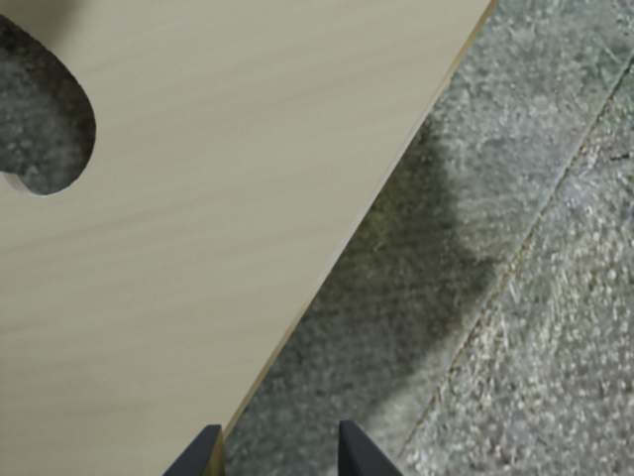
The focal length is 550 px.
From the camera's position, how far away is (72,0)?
1.037 feet

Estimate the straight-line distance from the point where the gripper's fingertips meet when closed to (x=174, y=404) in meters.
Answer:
0.190

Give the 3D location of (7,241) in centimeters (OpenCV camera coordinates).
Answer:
(-17.9, 0.2, 31.5)

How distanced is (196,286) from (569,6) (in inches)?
14.72

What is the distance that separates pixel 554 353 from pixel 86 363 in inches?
12.40

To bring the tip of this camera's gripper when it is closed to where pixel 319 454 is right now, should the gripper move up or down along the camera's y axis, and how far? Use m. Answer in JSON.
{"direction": "down", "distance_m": 0.104}

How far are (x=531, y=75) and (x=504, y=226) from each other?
4.86 inches

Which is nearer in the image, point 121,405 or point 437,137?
point 121,405

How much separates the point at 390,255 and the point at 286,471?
0.539ft

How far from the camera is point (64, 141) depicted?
38.2 cm

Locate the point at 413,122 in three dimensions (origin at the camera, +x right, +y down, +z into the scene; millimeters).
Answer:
(47, -56, 263)

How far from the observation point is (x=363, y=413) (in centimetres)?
37.6

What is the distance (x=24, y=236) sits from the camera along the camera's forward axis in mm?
313

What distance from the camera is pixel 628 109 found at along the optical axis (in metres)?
0.432

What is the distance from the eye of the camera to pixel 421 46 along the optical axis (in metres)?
0.265

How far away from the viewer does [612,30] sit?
44.1 cm

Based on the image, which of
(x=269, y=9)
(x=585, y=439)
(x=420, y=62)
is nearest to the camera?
(x=420, y=62)

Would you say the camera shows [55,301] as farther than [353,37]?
Yes

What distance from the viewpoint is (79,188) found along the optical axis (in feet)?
1.004

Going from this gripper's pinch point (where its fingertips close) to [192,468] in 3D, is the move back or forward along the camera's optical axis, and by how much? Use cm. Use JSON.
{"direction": "back", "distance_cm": 2.5}

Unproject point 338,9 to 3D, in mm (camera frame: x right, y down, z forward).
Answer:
(11, -116, 277)

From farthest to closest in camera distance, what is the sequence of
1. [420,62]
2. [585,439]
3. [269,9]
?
[585,439] > [269,9] > [420,62]

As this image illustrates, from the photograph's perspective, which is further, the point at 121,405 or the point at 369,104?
the point at 121,405

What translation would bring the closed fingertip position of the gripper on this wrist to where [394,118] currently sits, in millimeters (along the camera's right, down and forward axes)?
(45, -100, 155)

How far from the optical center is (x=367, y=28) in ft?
0.894

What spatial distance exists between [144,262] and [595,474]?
34.3 cm

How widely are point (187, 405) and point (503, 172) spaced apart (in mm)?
282
